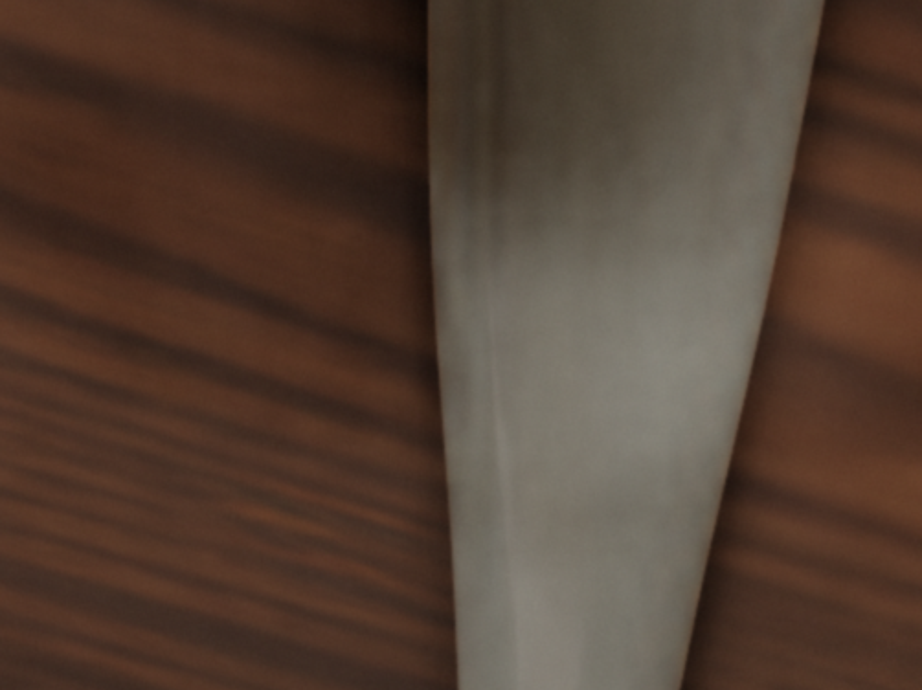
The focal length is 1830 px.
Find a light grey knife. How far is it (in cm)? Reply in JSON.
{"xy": [625, 147], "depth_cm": 10.1}
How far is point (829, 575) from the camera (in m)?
0.12
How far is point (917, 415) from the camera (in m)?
0.12
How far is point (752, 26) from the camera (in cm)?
9.9
